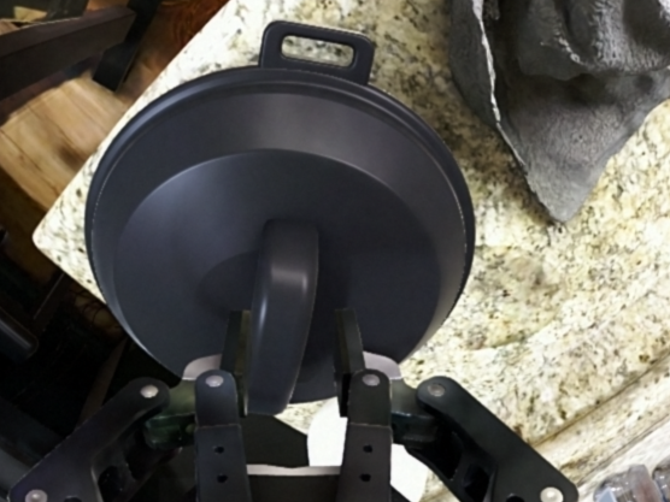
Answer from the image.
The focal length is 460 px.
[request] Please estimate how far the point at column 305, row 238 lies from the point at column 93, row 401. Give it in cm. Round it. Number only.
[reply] 141
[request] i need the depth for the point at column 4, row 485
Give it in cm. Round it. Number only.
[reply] 82
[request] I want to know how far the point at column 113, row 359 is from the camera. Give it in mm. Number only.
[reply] 1429
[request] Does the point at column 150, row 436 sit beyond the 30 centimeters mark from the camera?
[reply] No.
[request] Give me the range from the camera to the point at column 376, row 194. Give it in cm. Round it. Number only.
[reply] 24
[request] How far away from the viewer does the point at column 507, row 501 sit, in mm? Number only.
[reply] 94
